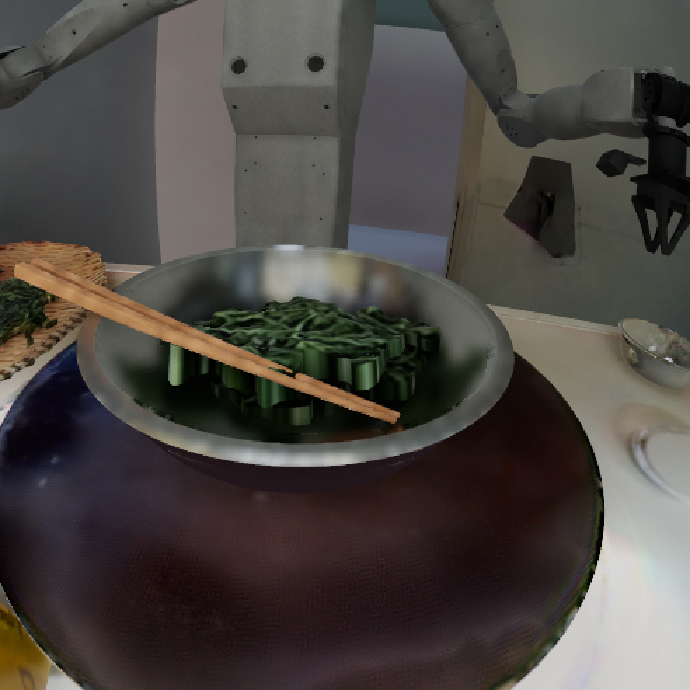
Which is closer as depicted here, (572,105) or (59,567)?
(59,567)

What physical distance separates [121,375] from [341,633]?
0.505ft

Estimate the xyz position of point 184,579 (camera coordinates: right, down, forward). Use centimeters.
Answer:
(-5.9, 8.9, 12.6)

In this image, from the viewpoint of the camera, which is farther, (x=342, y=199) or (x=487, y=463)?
(x=342, y=199)

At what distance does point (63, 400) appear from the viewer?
8.02 inches

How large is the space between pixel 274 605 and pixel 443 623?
62mm

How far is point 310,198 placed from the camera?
632 millimetres

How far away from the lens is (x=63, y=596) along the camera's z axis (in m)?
0.105

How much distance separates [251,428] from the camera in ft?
0.673

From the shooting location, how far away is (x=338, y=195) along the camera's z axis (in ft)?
2.085

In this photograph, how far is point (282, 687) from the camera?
0.095 metres

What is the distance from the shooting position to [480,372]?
0.192 meters

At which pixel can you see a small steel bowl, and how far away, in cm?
(636, 351), 38.0 cm

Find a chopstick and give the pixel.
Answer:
(20, 272)

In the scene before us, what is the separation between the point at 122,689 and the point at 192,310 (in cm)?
22.5

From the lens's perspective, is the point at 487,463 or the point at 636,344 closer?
the point at 487,463

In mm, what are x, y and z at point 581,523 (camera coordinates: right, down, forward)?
(116, 87, 160)

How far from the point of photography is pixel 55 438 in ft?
0.577

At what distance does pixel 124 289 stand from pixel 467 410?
0.623ft
